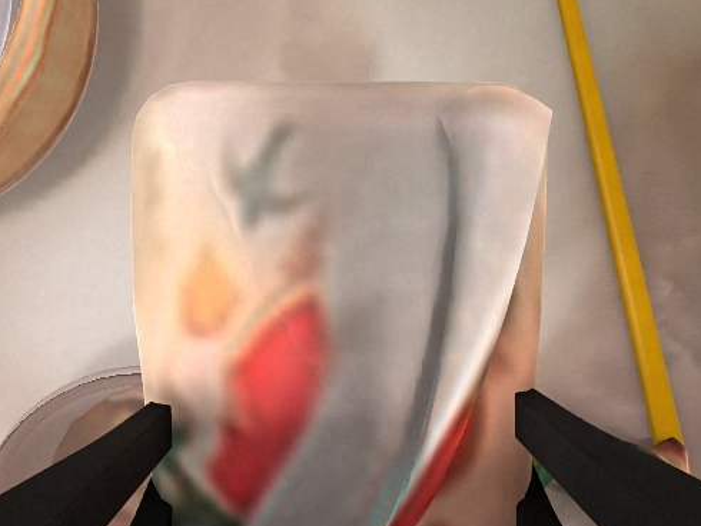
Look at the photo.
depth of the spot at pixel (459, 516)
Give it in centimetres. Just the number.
8.9
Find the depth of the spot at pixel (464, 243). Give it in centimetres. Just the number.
7.7
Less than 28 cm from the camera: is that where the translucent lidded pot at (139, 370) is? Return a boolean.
True
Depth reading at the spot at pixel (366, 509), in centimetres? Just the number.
8.7
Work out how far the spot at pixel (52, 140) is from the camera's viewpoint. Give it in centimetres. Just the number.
20.8
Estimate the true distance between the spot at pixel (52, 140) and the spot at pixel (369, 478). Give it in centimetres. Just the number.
22.2
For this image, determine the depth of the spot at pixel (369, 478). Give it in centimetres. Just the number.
8.7
